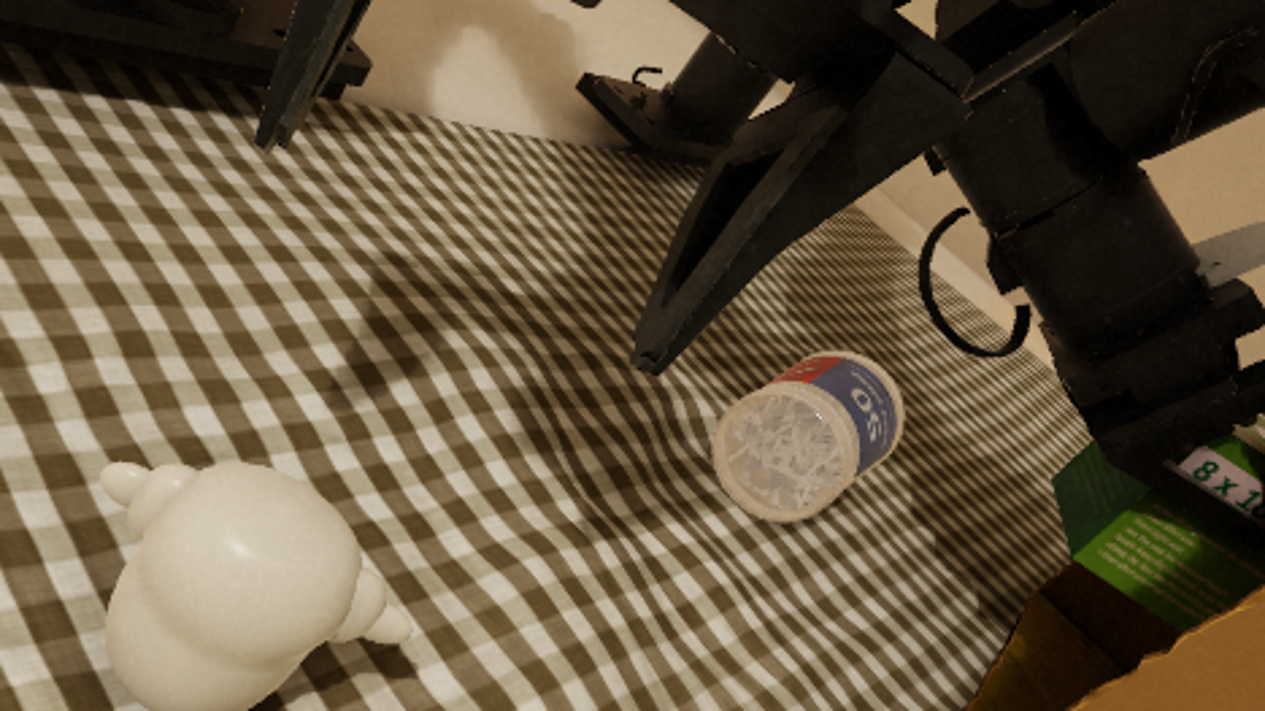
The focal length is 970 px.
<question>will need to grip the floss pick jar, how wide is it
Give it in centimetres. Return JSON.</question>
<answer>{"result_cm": 6.0}</answer>
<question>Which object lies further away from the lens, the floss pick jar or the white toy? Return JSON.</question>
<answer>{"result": "floss pick jar"}</answer>
